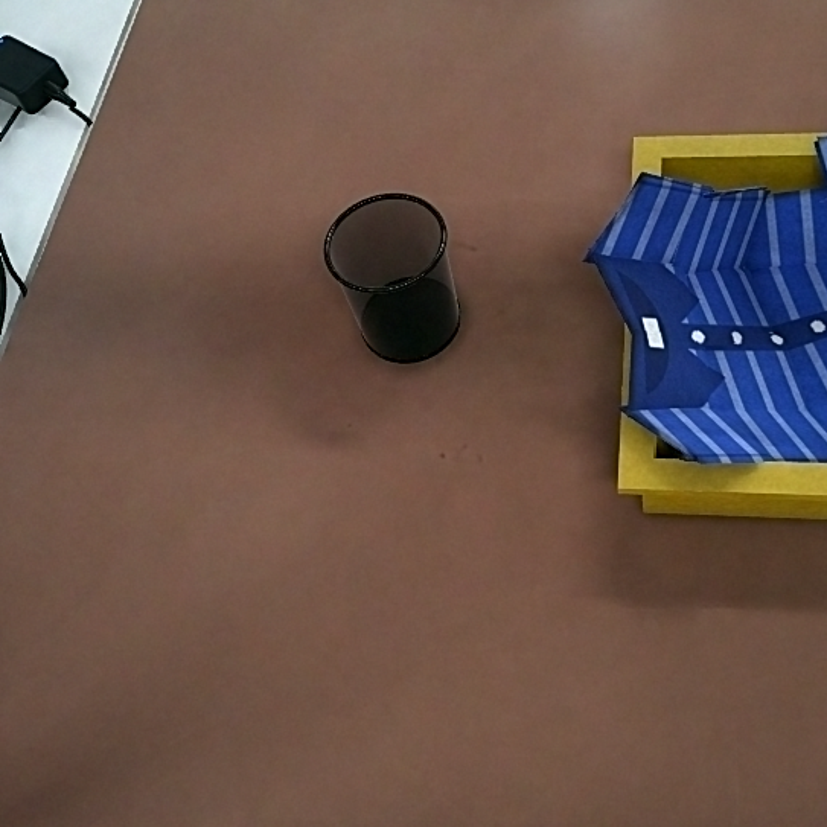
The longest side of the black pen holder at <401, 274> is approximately 13.0 centimeters.
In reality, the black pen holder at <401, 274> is 8.0 centimeters wide.
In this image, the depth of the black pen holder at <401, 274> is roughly 89.3 centimeters.
